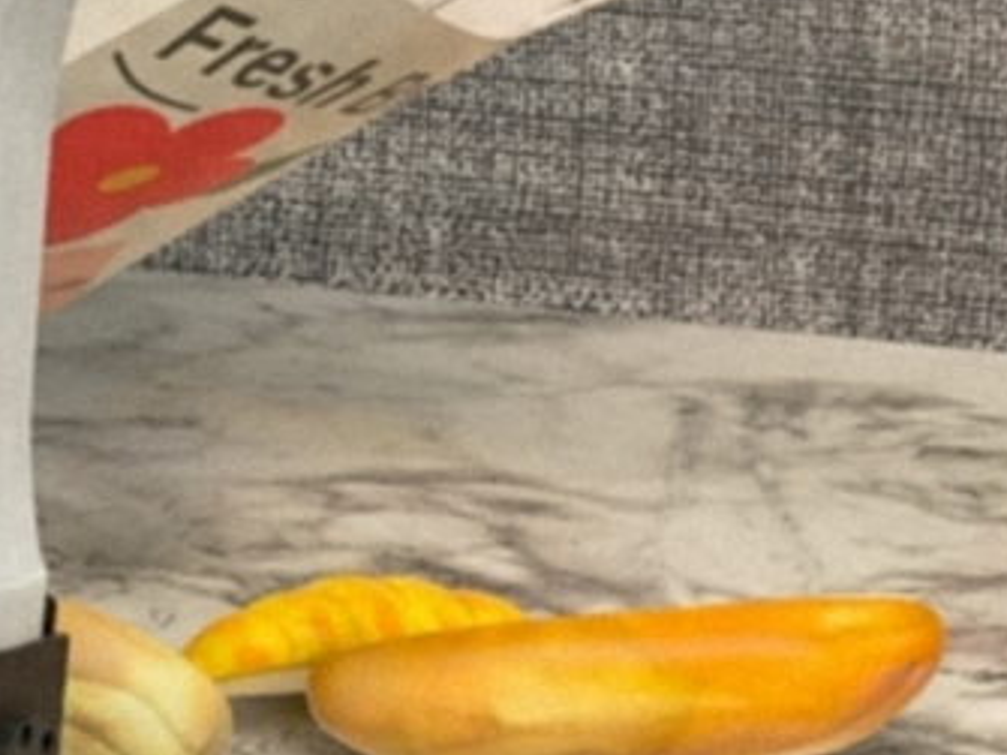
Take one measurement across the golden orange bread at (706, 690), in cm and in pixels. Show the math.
Real size ≈ 19.0 cm
Edges: (319, 722), (934, 672)
Apparent size = √((934 - 319)² + (722 - 672)²) = 617 px
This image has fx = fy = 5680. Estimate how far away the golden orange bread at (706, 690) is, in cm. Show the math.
Depth = focal length · real size / apparent size = 5680 · 19.0 / 617 = 174.9 cm
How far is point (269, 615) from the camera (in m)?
1.769
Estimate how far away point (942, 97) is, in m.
2.172
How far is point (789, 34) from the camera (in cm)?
217.6
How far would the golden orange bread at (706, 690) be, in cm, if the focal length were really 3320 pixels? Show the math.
Depth = focal length · real size / apparent size = 3320 · 19.0 / 617 = 102.2 cm
